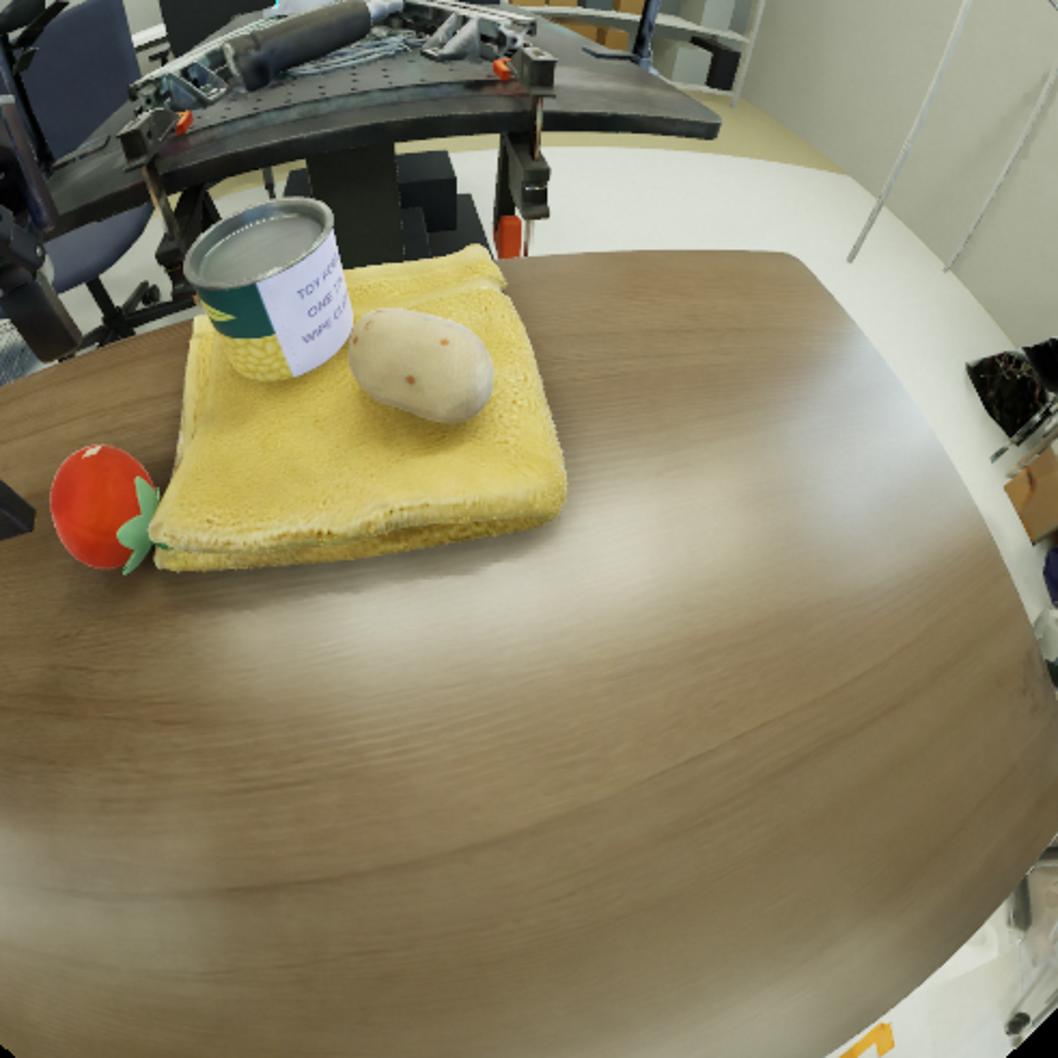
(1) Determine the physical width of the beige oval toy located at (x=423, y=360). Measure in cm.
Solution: ~3.5 centimetres
